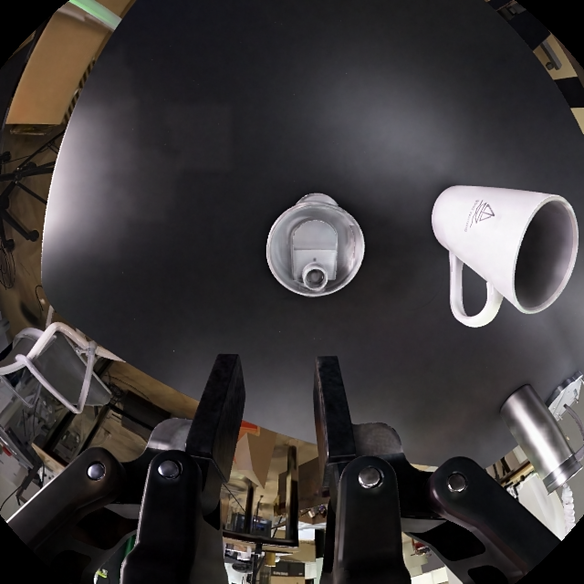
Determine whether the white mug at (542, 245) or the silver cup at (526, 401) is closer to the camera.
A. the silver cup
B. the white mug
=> B.
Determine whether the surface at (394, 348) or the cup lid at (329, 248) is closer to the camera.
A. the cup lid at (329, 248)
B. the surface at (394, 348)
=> A.
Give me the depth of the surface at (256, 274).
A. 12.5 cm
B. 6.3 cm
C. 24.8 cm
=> C.
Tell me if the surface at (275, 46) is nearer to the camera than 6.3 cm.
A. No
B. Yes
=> A.
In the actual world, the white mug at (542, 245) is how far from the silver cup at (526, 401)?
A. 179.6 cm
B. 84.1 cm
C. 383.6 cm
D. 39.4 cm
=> D.
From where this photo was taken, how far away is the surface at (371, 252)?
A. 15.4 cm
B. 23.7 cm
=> B.
